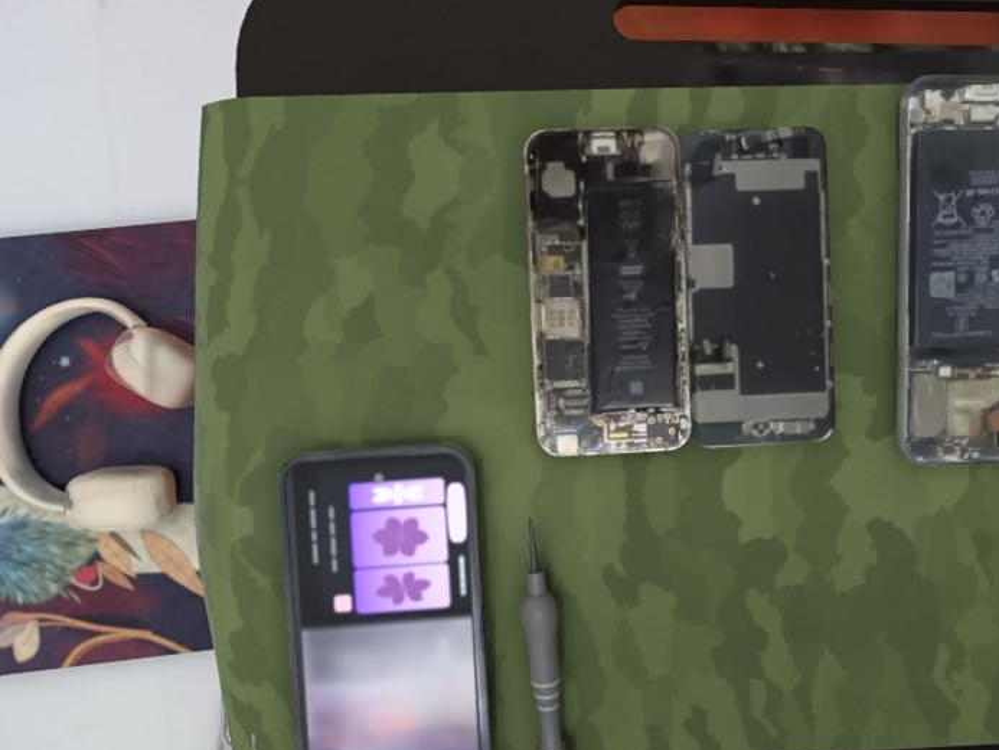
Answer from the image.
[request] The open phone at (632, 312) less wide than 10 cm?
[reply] Yes.
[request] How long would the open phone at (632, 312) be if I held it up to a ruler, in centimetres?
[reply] 13.8
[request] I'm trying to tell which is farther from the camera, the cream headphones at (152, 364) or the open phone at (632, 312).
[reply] cream headphones
